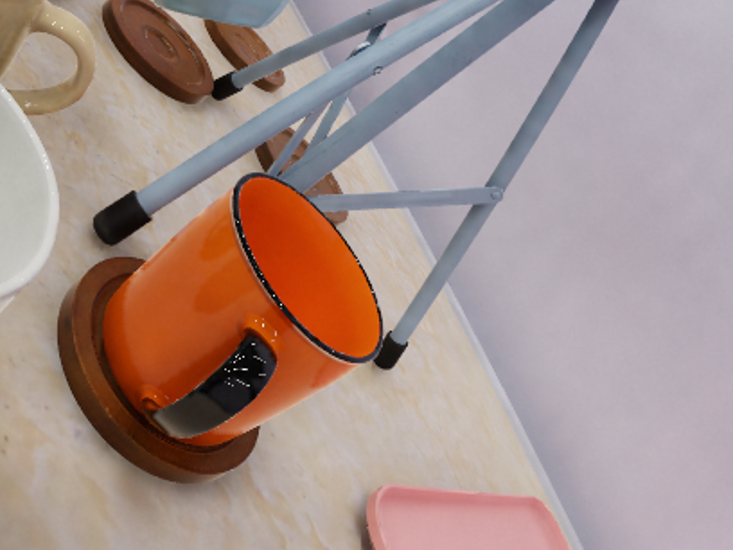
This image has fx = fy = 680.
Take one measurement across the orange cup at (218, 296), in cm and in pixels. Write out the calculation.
Real size: about 8.1 cm
Edge pixels: (169, 239), (305, 398)
Size in pixels = sqrt((305 - 169)^2 + (398 - 239)^2) = 209 px
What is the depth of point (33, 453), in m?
0.216
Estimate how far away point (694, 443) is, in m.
0.593
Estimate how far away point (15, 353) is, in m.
0.237
